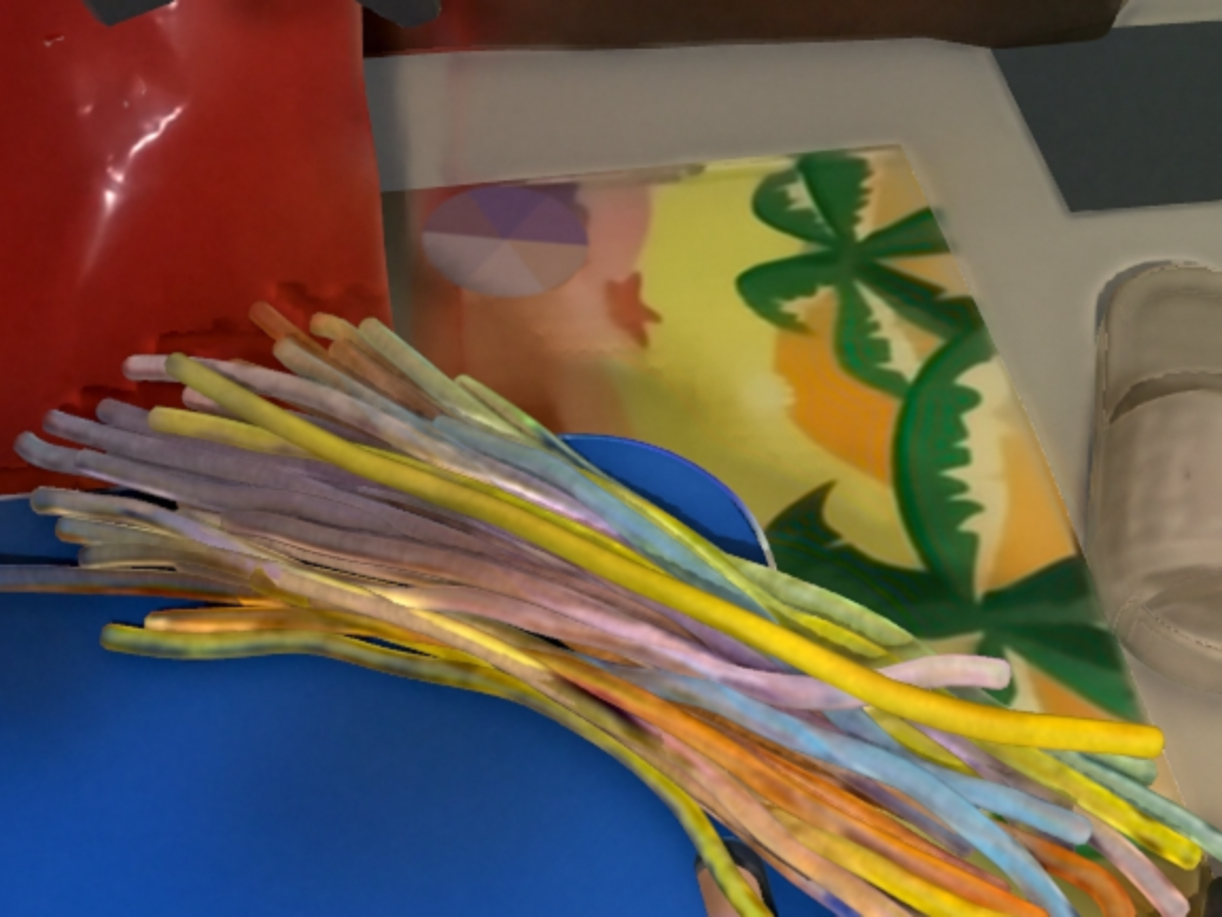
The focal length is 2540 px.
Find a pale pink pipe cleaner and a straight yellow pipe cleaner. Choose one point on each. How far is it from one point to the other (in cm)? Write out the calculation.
Pale pink pipe cleaner: pixel (444, 597), depth ≈ 73.6 cm
Straight yellow pipe cleaner: pixel (459, 499), depth ≈ 73.2 cm
Gap in the image plane ≈ 2.9 cm
Depth gap = 73.6 - 73.2 = 0.4 cm
Total distance = √(gap in the image plane² + depth gap²) = √(2.9² + 0.4²) = 2.9 cm
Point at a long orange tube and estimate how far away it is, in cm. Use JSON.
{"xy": [813, 816], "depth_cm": 67.8}
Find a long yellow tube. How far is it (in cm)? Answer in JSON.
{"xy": [677, 801], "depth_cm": 70.9}
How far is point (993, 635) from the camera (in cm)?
107.9
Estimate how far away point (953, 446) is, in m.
1.16
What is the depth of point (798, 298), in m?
1.22
